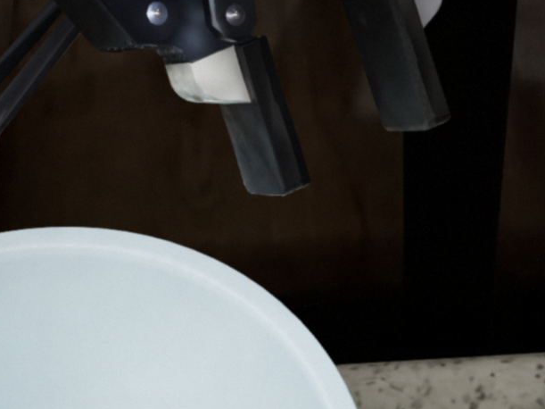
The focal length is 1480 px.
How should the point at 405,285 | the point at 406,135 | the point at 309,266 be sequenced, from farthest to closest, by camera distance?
the point at 309,266 > the point at 405,285 > the point at 406,135

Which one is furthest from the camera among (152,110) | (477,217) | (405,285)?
(152,110)

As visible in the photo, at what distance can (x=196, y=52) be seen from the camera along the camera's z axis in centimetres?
34.1

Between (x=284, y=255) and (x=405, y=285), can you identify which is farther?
(x=284, y=255)

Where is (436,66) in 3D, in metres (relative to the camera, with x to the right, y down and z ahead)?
(0.121, -0.101, 1.090)

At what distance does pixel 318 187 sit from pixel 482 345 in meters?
0.31

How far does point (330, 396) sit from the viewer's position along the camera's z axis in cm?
39.8

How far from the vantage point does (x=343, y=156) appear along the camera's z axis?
1664 millimetres

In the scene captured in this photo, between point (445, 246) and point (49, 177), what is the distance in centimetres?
56.9

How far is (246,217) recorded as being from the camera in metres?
1.62

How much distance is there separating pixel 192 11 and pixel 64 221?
4.312 feet

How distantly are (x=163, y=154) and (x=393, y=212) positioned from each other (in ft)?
0.90

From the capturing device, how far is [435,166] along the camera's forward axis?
1187 mm

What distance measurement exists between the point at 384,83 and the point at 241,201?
126.0 centimetres

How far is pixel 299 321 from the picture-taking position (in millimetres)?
413

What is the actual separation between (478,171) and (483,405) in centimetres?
71.9

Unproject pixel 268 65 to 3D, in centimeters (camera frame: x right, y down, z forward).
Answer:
(-0.1, -3.2, 34.7)

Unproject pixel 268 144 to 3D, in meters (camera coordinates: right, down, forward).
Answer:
(-0.001, -0.014, 0.350)

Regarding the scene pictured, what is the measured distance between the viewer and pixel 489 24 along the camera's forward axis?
1054 mm

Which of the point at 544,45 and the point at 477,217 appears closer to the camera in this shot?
the point at 477,217

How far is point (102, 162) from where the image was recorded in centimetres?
168.3

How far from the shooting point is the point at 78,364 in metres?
0.46

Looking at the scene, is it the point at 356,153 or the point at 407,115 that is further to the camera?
the point at 356,153
